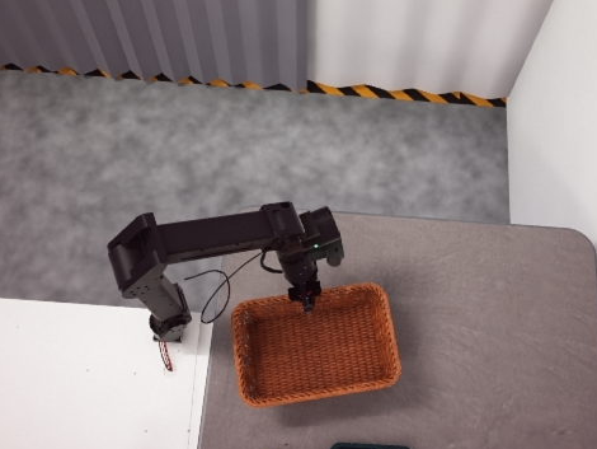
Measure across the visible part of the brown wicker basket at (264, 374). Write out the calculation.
Real size ≈ 29.6 cm
Edges: (235, 357), (393, 332)
Size in pixels = sqrt((393 - 235)^2 + (357 - 332)^2) = 160 px
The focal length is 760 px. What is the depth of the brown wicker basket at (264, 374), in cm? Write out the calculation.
Depth = focal length * real size / size in pixels = 760 * 29.6 / 160 = 140.6 cm
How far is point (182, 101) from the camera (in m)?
2.603
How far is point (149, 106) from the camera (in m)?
2.589
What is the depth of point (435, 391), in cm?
149.1
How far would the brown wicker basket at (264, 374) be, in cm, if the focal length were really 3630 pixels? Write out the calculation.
Depth = focal length * real size / size in pixels = 3630 * 29.6 / 160 = 671.5 cm
